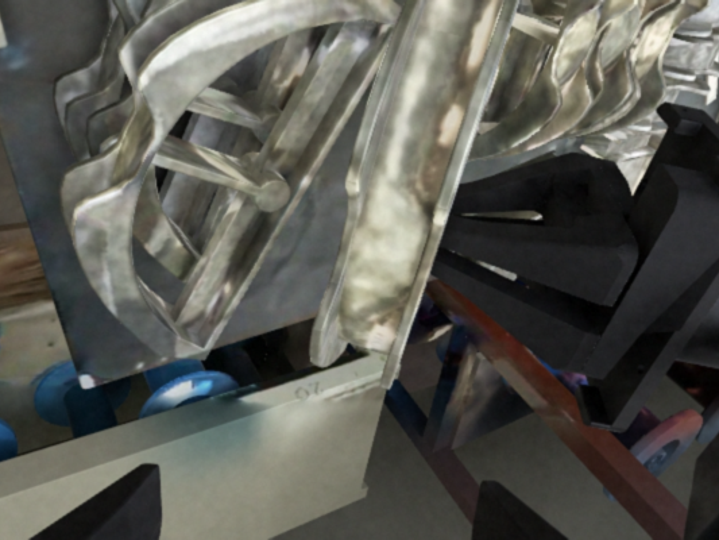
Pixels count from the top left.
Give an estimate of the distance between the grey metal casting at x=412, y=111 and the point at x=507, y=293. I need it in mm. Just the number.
65
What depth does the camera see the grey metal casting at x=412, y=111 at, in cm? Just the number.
18.6
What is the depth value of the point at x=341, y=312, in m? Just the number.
0.228
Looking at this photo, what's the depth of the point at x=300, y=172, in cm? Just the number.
28.0
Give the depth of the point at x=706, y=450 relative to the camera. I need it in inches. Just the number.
6.9
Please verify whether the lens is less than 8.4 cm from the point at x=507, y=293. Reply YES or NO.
NO
